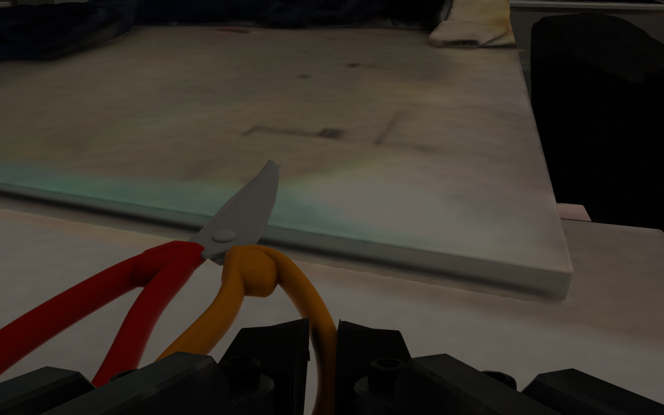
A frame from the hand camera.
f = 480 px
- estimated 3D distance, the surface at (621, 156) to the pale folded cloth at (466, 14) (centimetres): 60.4
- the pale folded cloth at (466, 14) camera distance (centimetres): 120.6
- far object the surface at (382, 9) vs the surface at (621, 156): surface at (382, 9)
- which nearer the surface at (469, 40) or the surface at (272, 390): surface at (272, 390)
